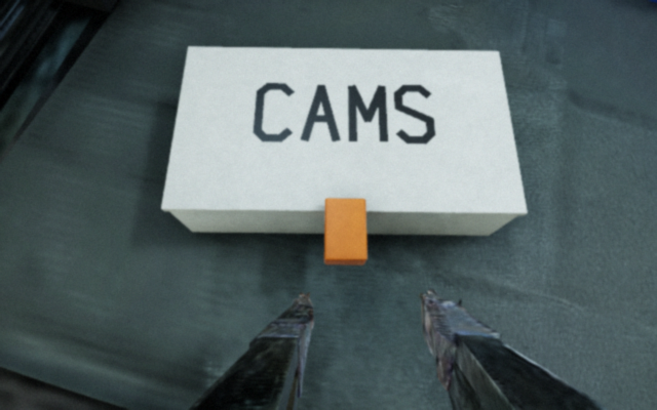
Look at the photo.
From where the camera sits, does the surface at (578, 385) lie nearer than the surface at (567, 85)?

yes

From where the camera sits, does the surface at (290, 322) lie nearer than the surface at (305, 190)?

yes

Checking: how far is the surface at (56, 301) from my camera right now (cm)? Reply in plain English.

That's 20.1 cm.

